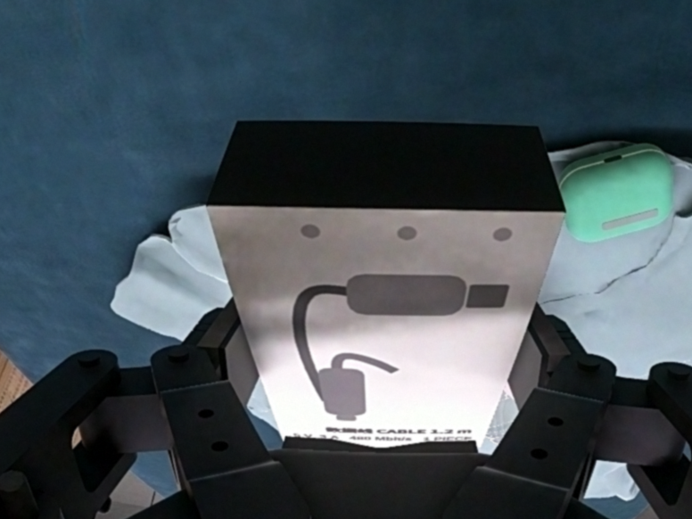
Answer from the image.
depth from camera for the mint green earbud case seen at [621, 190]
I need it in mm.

approximately 215 mm

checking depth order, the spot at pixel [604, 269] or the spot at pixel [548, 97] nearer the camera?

the spot at pixel [548, 97]

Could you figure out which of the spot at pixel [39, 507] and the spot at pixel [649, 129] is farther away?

the spot at pixel [649, 129]

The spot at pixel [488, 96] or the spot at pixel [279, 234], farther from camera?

the spot at pixel [488, 96]

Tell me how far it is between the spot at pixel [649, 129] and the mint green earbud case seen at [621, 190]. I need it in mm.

approximately 38 mm

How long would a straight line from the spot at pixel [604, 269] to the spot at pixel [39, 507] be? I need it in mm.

approximately 289 mm

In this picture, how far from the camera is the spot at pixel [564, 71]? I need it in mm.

approximately 207 mm

